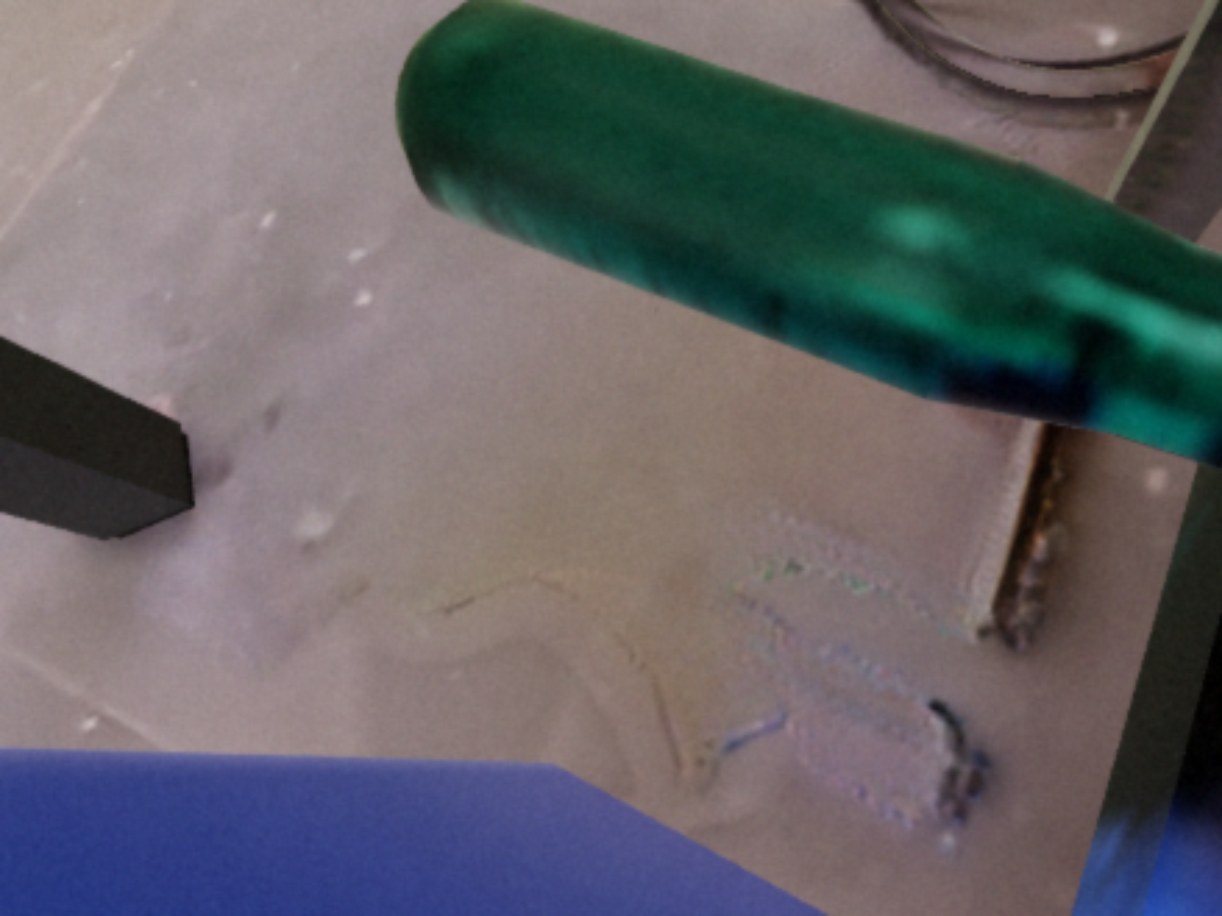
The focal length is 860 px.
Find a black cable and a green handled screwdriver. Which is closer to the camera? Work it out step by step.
Black cable: at (1028, 76), depth: about 47.2 cm
Green handled screwdriver: at (713, 154), depth: about 8.1 cm
Compare the depths: 8.1 < 47.2
Answer: green handled screwdriver
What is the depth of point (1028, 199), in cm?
7.5
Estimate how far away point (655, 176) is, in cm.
8.3
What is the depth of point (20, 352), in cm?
42.2
